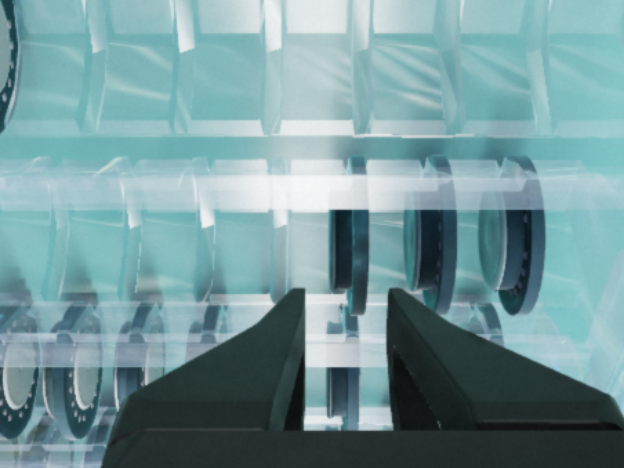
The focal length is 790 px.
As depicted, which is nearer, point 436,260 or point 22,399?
point 436,260

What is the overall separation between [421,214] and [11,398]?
0.13 metres

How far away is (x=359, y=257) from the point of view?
17.7 cm

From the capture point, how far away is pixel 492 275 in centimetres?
19.5

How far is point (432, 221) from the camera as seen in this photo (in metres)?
0.18

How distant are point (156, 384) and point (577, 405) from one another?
5.3cm

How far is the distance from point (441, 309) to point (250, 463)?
0.10m

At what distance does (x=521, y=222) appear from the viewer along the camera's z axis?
18.4 cm

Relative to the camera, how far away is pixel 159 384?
0.343 ft

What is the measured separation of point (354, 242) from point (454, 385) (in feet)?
0.24

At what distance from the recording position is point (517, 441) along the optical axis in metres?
0.09

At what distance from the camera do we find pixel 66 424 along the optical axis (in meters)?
0.22

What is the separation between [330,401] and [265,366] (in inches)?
4.43

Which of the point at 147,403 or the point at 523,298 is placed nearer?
the point at 147,403

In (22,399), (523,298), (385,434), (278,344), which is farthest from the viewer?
(22,399)

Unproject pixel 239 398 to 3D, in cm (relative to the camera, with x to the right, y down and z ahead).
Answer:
(-0.9, 2.0, 9.9)

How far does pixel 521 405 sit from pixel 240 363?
40mm

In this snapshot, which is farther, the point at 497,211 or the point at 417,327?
the point at 497,211

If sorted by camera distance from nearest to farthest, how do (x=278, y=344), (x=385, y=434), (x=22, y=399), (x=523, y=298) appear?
(x=385, y=434), (x=278, y=344), (x=523, y=298), (x=22, y=399)

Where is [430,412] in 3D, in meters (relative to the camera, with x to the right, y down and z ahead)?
(0.023, 0.035, 0.155)

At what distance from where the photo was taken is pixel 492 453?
0.299 ft

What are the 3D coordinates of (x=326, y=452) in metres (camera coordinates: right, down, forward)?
(0.002, 0.025, 0.091)

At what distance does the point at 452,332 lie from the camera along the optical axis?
13.2 centimetres
